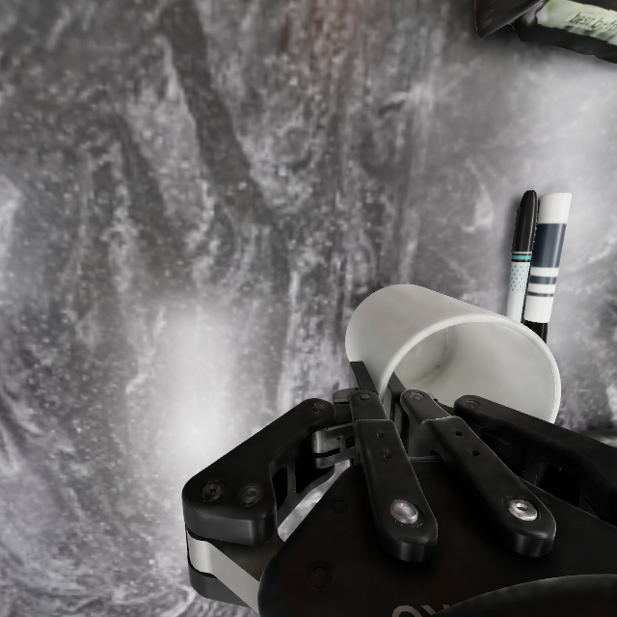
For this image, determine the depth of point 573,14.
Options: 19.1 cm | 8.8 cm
19.1 cm

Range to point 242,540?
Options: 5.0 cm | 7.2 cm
7.2 cm

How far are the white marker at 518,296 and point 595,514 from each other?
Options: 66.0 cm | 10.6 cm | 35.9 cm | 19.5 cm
19.5 cm

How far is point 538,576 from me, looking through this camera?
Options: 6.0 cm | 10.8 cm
6.0 cm

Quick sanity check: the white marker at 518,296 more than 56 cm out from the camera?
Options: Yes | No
No

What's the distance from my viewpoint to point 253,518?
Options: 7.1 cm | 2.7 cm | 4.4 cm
7.1 cm

